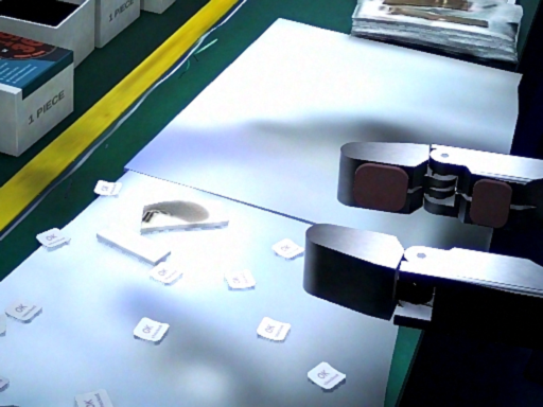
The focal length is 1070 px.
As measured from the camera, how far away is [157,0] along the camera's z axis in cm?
122.1

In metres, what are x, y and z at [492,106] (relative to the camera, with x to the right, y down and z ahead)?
(0.227, -0.100, 1.097)

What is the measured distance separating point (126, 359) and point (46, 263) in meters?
0.123

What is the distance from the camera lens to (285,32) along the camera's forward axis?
3.938 feet

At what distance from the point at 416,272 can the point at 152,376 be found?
0.252 metres

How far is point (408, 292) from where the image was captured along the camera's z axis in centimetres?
53.7

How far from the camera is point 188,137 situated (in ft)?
3.212

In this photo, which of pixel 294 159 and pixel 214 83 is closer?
pixel 294 159

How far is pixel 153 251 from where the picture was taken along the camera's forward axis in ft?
2.678

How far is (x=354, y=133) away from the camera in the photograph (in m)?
1.019

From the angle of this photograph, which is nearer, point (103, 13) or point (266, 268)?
point (266, 268)

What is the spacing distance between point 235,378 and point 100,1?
0.535m

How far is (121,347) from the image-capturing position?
730 millimetres

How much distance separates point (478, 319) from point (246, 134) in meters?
0.500

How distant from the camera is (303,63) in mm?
1137

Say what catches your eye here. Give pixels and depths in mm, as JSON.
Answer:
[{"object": "white label", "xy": [281, 330], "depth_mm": 759}]

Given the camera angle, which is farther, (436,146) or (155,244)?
(155,244)

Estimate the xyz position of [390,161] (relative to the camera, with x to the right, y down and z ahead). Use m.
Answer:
(0.069, -0.024, 0.618)
